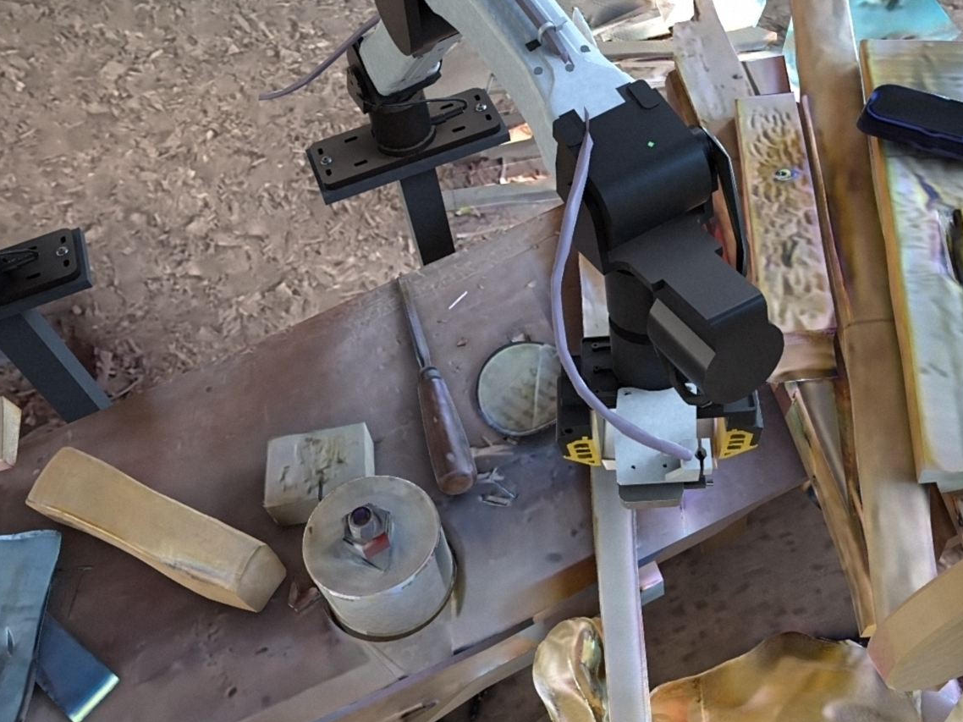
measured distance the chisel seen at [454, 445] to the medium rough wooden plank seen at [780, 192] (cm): 36.7
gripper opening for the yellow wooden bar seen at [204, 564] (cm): 5.4
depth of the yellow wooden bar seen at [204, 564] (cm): 78.7
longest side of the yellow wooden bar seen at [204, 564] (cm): 22.2
